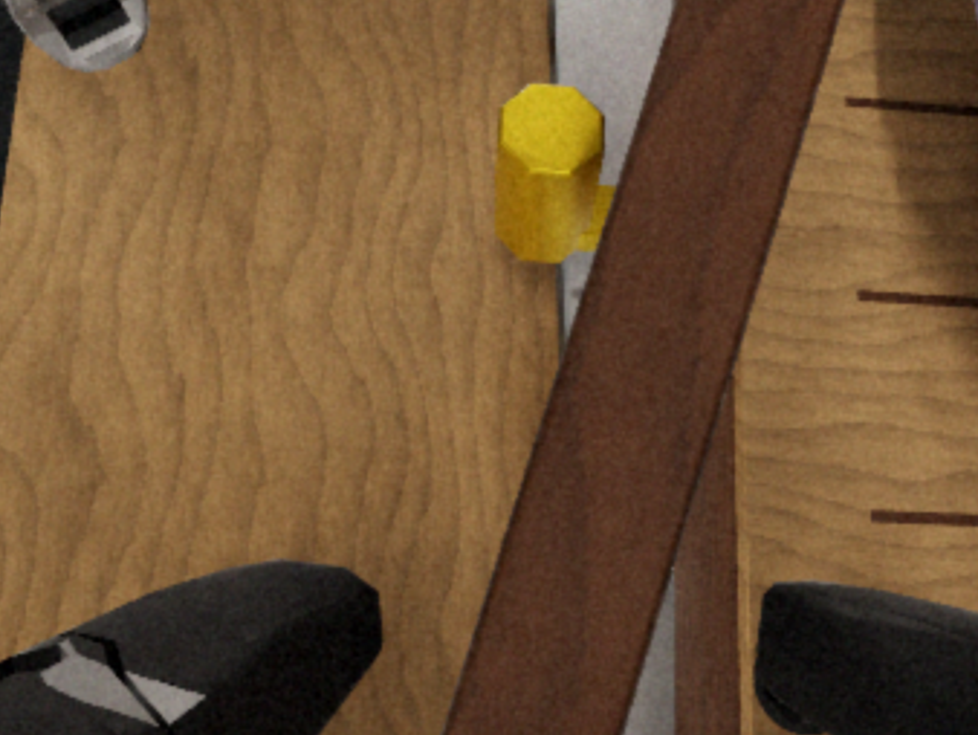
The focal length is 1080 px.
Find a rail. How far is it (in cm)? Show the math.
Pixel: (513, 724)
Endpoints: (558, 368), (719, 418)
Apparent size = sqrt((719 - 558)**2 + (418 - 368)**2) = 169 px
Actual size ~ 1.2 cm
Depth = focal length * actual size / apparent size = 1080 * 1.2 / 169 = 7.7 cm
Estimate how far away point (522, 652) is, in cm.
7.4
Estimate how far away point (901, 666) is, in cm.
6.9
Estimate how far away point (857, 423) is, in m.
0.138
